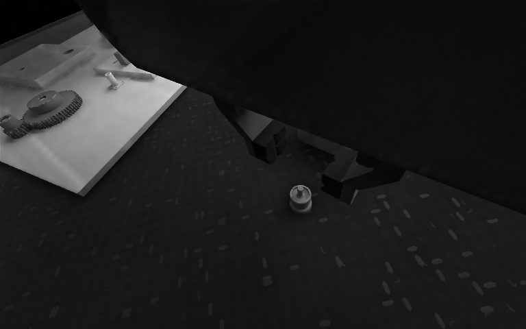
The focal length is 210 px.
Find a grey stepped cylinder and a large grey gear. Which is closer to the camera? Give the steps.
Grey stepped cylinder: pixel (301, 201), depth ≈ 13.1 cm
Large grey gear: pixel (66, 101), depth ≈ 25.8 cm
Depths: 13.1 < 25.8
Answer: grey stepped cylinder
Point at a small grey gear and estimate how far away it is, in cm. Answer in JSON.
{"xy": [10, 123], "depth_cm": 23.3}
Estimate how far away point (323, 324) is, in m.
0.10
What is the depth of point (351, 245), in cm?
12.5
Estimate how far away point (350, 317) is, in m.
0.10
